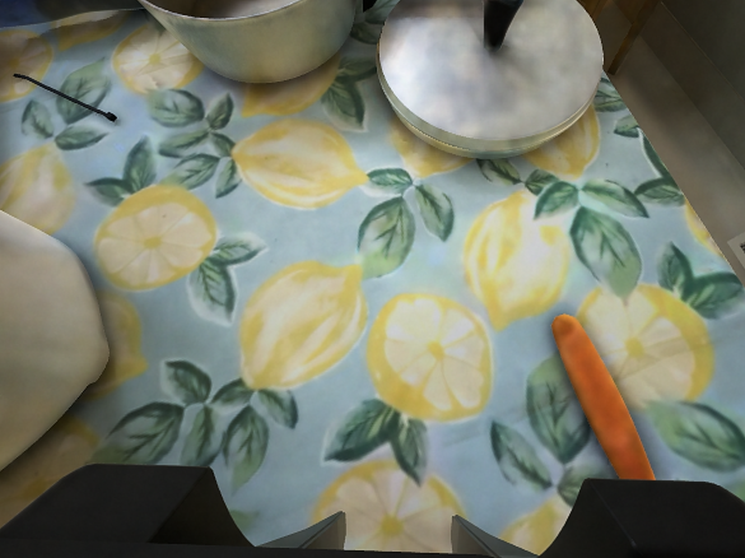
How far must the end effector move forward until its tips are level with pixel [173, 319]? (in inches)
The along-axis distance from the fingertips to pixel [173, 319] works out to 3.2 inches.
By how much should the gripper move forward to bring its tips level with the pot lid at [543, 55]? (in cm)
Depth-wise, along the approach, the pot lid at [543, 55] lies in front of the fingers by 14.9 centimeters.
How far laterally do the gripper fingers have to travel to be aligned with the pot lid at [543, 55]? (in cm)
The arm's lateral step to align the jaws with the pot lid at [543, 55] is 9.2 centimeters right.
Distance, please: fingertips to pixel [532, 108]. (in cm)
Distance from the claw tips to pixel [532, 108] is estimated at 23.7 centimeters.
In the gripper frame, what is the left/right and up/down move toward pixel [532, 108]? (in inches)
Aligning the claw with pixel [532, 108] in the end effector's frame takes 3.2 inches right and 7.2 inches up.
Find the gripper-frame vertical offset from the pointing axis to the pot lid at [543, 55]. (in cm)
For the arm to point straight at the pot lid at [543, 55], its up/down shift in the gripper's frame is 21.9 centimeters up.
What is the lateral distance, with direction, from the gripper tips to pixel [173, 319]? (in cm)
Compared with the fingertips, pixel [173, 319] sits off to the side by 13.9 centimeters left.
